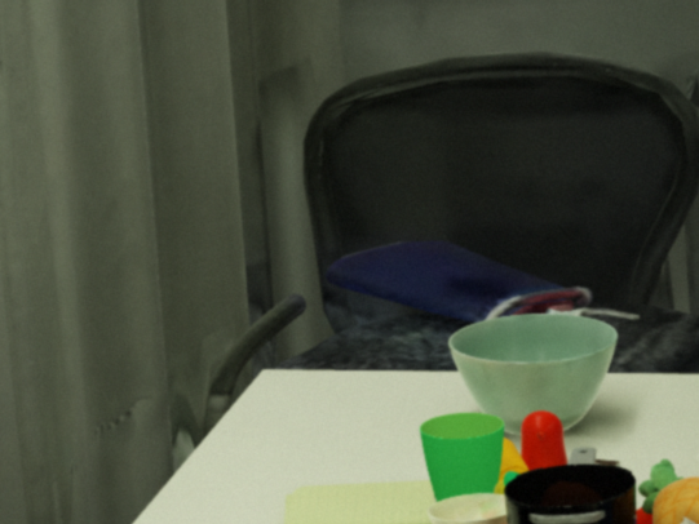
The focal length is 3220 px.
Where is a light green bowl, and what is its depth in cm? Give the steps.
Pixel: (536, 365)
Opposite edges: (462, 379), (608, 366)
Size in pixels = √((608 − 462)² + (379 − 366)²) = 147 px
Actual size ≈ 14.2 cm
Distance = focal length × actual size / size in pixels = 3220 × 14.2 / 147 = 311.0 cm
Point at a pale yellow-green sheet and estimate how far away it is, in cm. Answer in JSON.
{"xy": [357, 509], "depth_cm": 295.7}
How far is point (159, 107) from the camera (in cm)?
398.6
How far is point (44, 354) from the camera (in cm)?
348.5
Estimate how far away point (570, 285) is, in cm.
403.5
